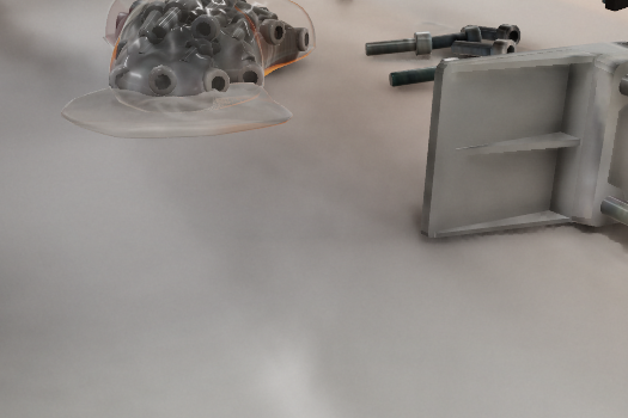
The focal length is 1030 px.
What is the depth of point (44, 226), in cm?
27.3
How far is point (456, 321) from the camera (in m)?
0.228
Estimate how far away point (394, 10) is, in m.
0.499
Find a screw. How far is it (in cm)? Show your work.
Pixel: (418, 42)
Opposite edges: (364, 43), (431, 43)
Size in the image = 431 - 364 = 67 px
True size: about 2.6 cm
Distance from the camera = focal length * true size / size in the image = 1030 * 2.6 / 67 = 40.0 cm
